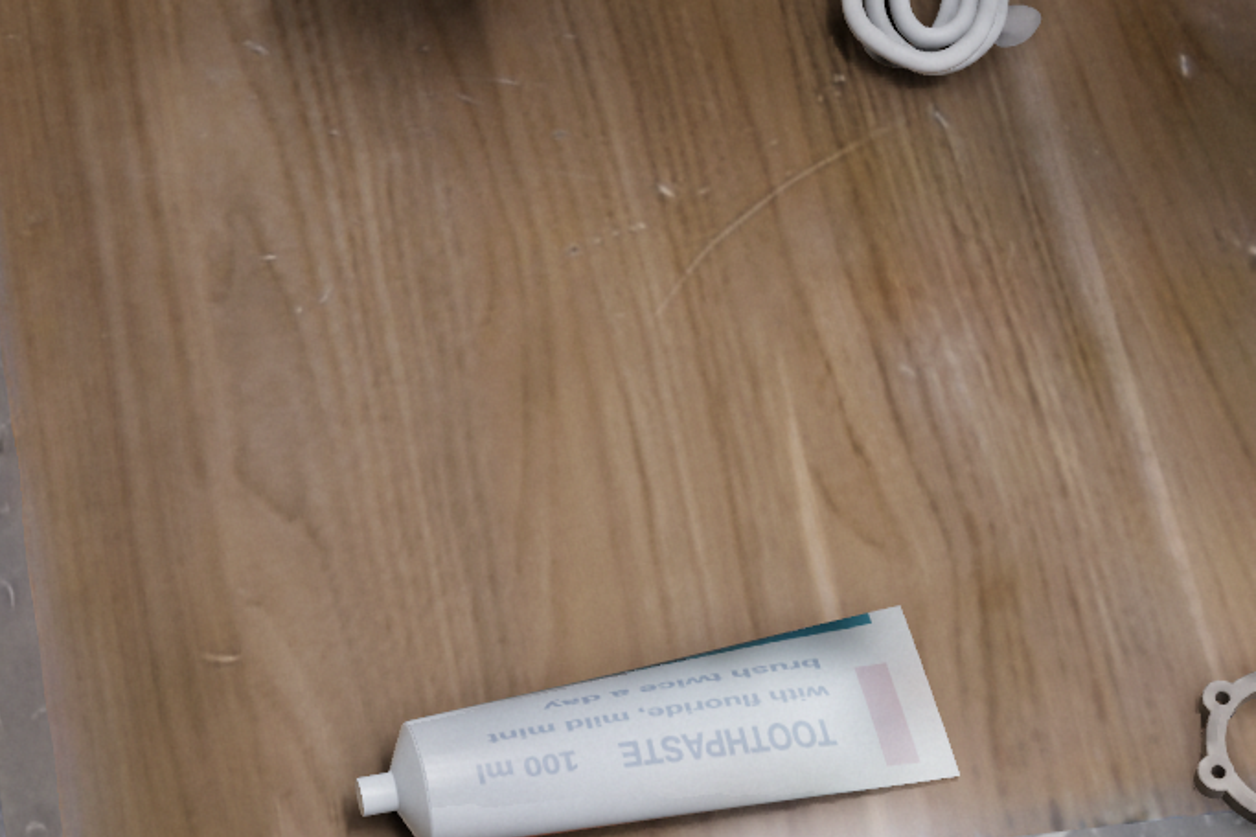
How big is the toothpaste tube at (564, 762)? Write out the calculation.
Real size ≈ 17.3 cm
Edges: (358, 804), (930, 690)
Size in pixels = √((930 - 358)² + (804 - 690)²) = 583 px
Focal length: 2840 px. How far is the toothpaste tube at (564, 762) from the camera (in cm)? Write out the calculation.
Distance from the camera = focal length · real size / size in pixels = 2840 · 17.3 / 583 = 84.3 cm
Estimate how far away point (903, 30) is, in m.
0.93
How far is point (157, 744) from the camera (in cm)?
82.6
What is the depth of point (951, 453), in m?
0.87
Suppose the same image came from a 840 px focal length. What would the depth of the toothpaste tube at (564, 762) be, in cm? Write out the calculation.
Distance from the camera = focal length · real size / size in pixels = 840 · 17.3 / 583 = 24.9 cm
